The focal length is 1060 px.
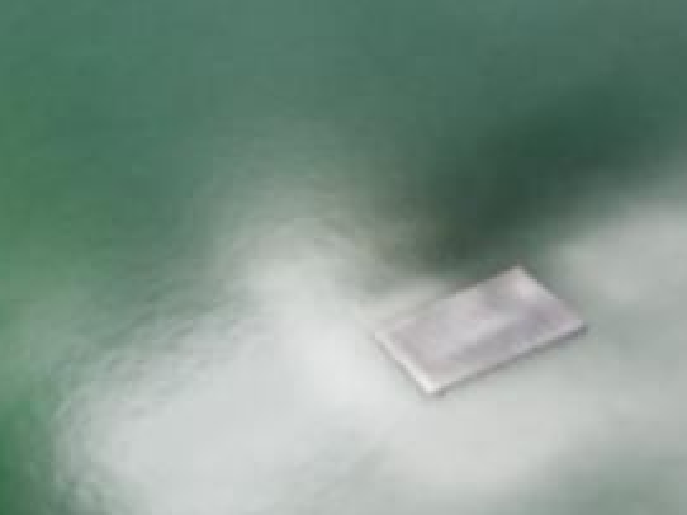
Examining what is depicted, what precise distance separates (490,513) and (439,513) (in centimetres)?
1.8

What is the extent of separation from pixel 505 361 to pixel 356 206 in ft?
0.421

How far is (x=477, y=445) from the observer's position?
42.4 cm

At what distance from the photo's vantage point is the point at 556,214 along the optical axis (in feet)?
1.711

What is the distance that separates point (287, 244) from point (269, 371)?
8.4 cm

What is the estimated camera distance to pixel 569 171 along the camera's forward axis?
544 millimetres

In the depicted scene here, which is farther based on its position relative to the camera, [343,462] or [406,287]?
[406,287]

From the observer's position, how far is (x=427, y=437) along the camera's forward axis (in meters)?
0.429

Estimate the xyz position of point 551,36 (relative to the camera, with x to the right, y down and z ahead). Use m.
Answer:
(0.118, -0.127, 0.638)

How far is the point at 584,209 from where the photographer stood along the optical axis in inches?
20.55

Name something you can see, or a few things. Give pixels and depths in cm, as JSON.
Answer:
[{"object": "small flat plate", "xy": [442, 328], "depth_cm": 46.9}]

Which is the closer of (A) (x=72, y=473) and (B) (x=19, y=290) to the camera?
(A) (x=72, y=473)

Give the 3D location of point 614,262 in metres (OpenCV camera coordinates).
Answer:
(0.119, 0.003, 0.493)

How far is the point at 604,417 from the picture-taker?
42.9 centimetres

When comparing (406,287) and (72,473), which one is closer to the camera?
(72,473)

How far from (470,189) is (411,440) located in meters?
0.160

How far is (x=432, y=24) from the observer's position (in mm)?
665

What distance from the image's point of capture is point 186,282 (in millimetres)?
513
